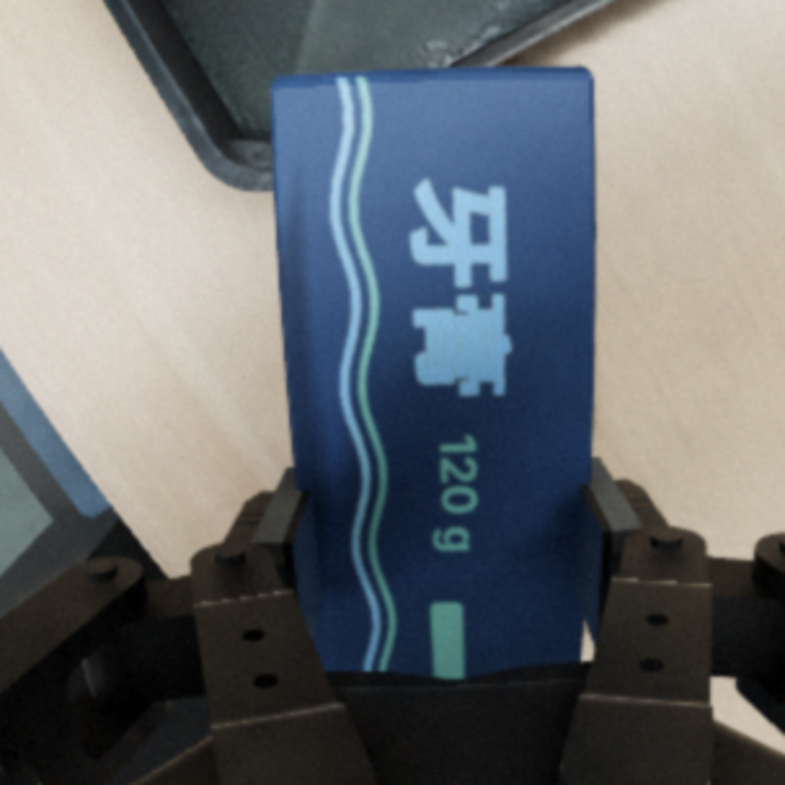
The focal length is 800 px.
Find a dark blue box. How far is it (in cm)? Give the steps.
Position in the image: (411, 339)
Opposite edges: (286, 379), (593, 366)
Size in pixels = √((593 - 286)² + (379 - 366)²) = 307 px
True size ≈ 5.1 cm
Depth = focal length × true size / size in pixels = 800 × 5.1 / 307 = 13.3 cm
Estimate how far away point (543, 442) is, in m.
0.135
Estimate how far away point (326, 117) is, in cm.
12.3
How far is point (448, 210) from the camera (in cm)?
12.6
